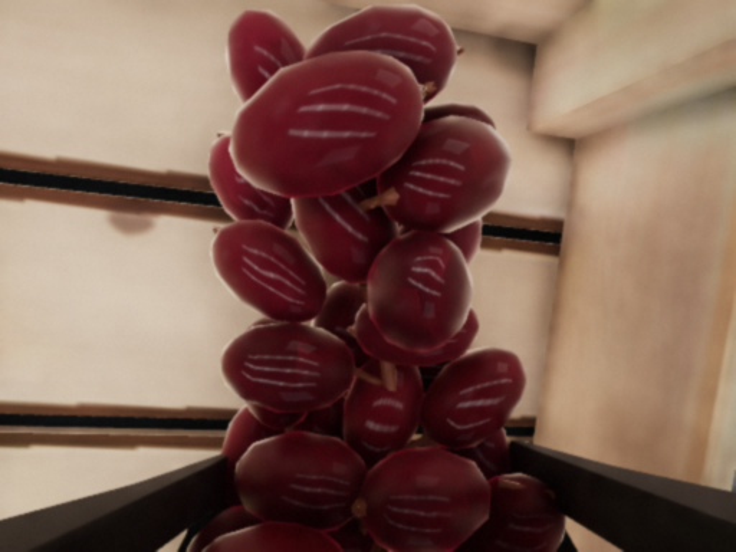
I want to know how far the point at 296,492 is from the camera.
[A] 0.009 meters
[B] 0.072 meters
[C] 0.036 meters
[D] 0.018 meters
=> [B]
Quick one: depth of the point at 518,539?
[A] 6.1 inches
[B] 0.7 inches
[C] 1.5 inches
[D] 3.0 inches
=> [D]
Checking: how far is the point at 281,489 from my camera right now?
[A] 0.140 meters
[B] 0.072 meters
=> [B]
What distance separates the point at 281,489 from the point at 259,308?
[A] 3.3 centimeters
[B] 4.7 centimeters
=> [A]
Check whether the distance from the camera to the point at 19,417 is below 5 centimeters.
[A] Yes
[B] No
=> [B]
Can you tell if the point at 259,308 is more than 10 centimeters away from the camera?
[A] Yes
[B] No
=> [B]
